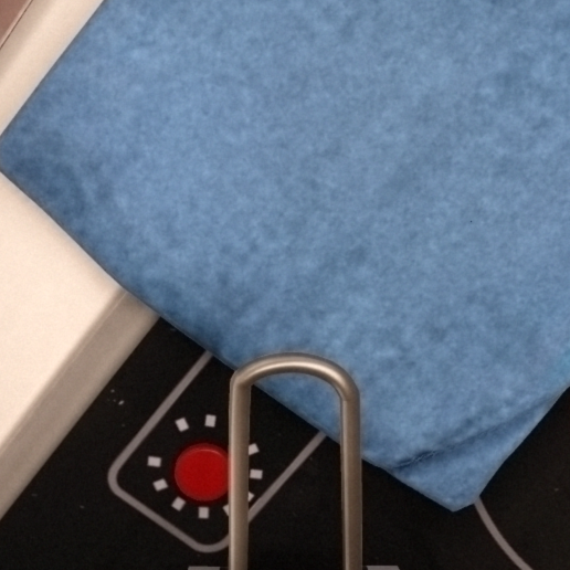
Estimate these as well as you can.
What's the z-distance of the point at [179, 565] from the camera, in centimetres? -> 17.6
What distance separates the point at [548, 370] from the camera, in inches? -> 6.2
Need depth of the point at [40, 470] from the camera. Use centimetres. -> 17.0
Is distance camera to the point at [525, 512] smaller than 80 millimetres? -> Nope
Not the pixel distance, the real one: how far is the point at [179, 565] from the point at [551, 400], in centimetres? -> 8.2
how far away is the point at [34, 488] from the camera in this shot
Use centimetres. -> 17.1
